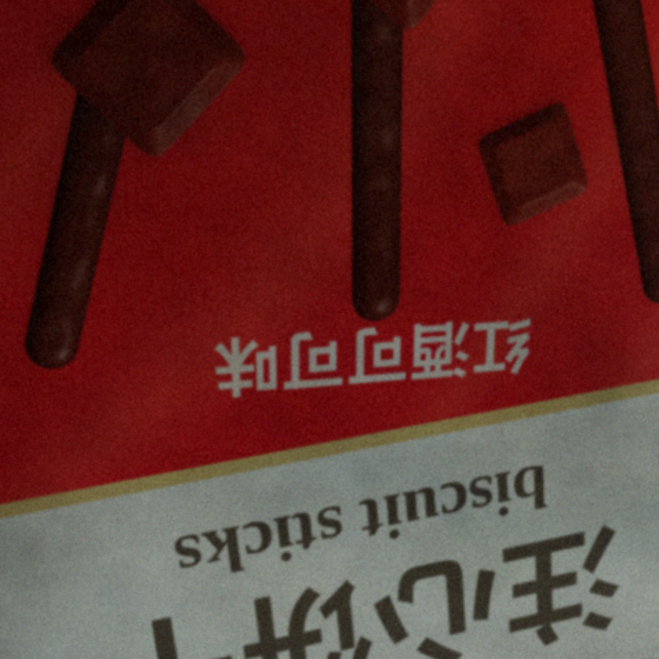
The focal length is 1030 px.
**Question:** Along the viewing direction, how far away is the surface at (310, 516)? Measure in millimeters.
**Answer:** The surface at (310, 516) sits about 103 millimeters away.

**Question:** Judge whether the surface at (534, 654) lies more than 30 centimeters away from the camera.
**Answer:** no

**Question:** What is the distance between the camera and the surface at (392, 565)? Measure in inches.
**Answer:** The camera is 4.2 inches from the surface at (392, 565).

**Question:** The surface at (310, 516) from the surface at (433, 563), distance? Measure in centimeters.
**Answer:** The distance is about 1.5 centimeters.

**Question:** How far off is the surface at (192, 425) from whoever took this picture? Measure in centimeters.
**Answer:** Estimated at 9.7 centimeters.

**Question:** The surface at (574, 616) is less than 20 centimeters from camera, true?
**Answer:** yes

